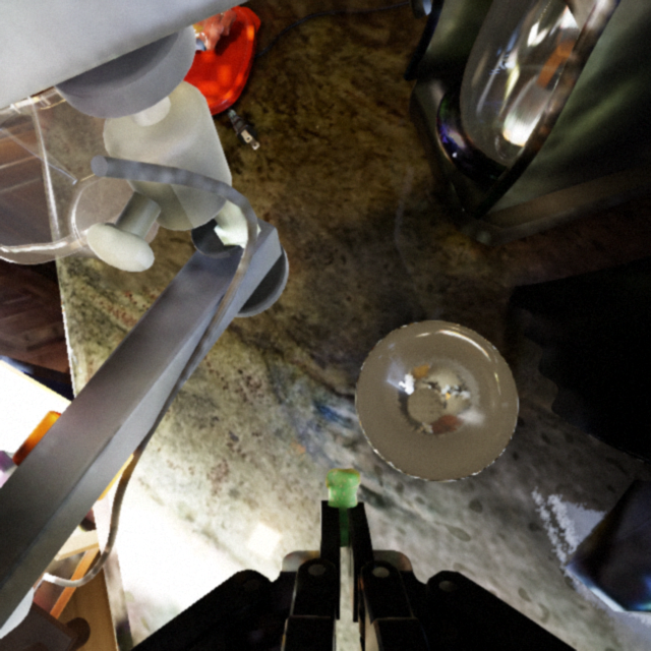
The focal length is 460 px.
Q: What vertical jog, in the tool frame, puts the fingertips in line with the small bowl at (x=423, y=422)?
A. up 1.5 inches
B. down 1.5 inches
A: B. down 1.5 inches
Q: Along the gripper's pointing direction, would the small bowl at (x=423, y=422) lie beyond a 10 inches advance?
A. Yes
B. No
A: B. No
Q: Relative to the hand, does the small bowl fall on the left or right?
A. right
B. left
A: A. right
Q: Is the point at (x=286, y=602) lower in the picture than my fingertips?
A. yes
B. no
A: A. yes
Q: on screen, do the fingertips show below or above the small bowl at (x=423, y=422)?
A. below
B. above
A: A. below
